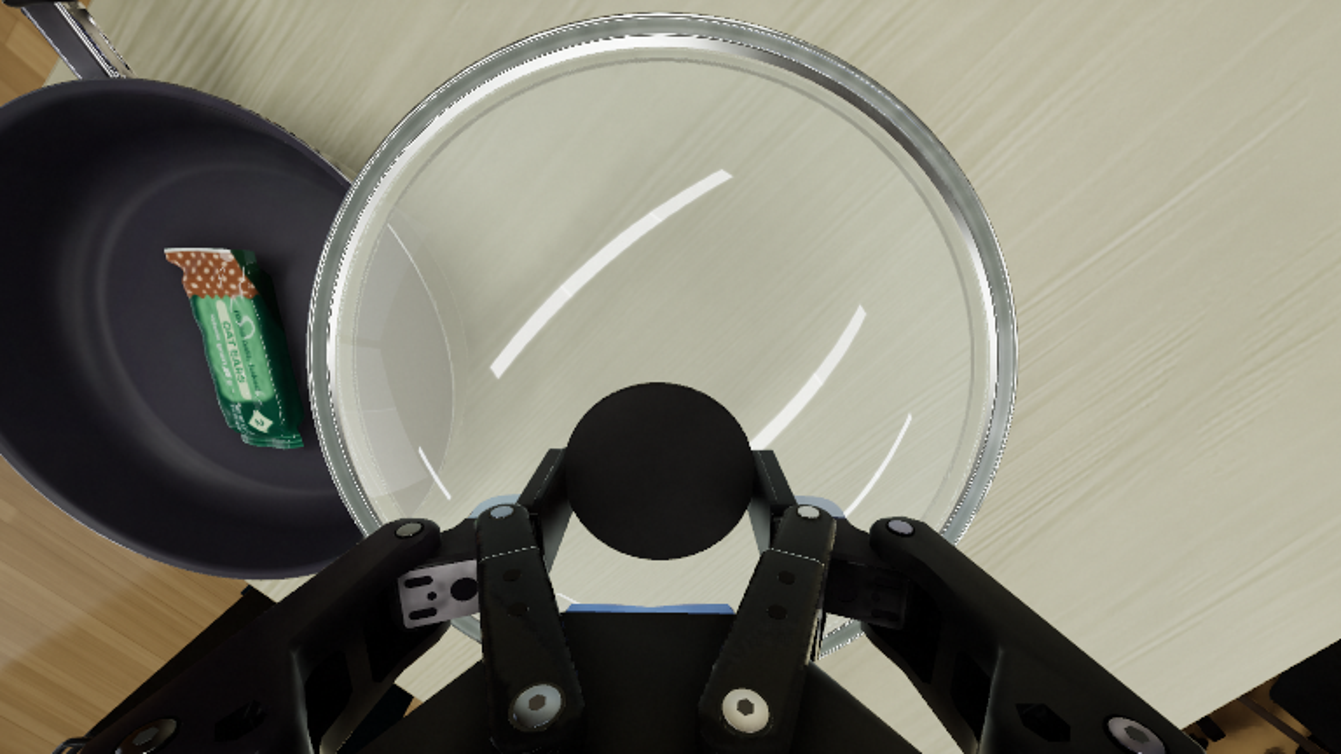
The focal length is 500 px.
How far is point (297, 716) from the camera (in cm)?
6.7
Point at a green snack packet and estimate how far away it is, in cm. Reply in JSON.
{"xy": [268, 402], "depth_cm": 31.0}
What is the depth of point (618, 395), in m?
0.141
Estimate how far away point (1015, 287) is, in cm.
31.4
